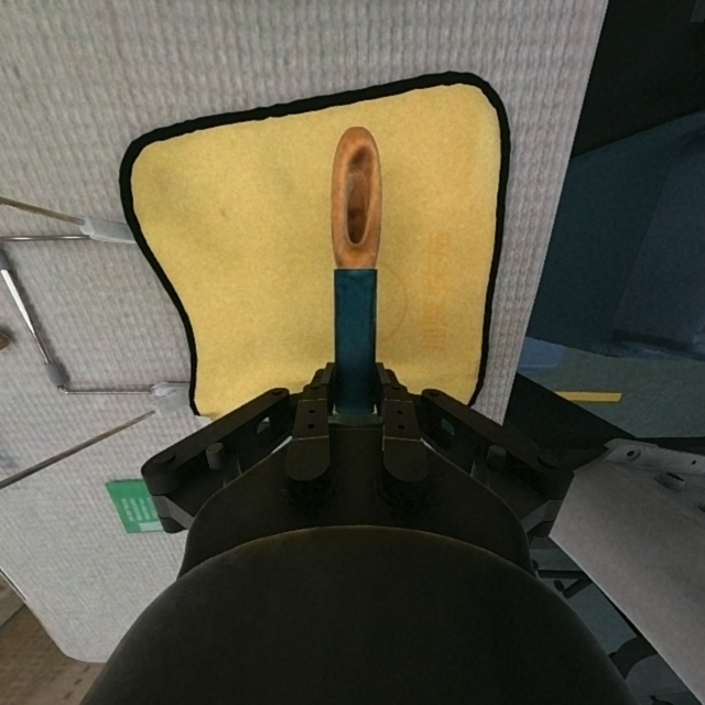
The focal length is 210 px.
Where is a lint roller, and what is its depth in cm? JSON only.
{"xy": [360, 229], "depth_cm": 12.9}
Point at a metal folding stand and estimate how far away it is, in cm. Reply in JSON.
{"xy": [181, 399], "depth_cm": 19.7}
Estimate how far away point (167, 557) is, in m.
0.307
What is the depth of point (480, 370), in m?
0.218
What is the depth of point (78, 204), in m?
0.170
